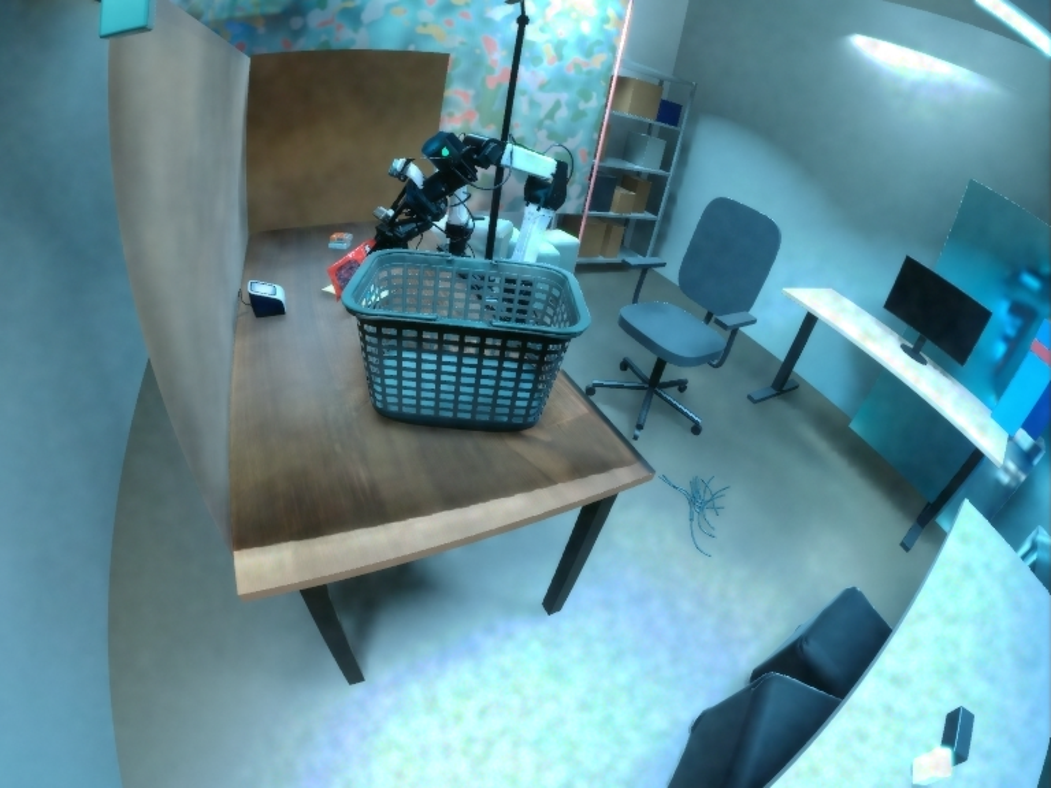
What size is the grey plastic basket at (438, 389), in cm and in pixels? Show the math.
Real span: about 36.8 cm
Opposite edges: (358, 331), (566, 352)
Span in pixels = sqrt((566 - 358)^2 + (352 - 331)^2) = 209 px
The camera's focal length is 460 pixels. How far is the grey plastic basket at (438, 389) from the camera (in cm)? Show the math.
Depth = focal length * real span / span in pixels = 460 * 36.8 / 209 = 81.0 cm
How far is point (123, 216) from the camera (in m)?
0.290
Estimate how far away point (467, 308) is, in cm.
102.0
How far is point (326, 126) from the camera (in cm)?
153.8
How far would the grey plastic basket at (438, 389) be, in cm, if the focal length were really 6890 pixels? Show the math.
Depth = focal length * real span / span in pixels = 6890 * 36.8 / 209 = 1213.2 cm
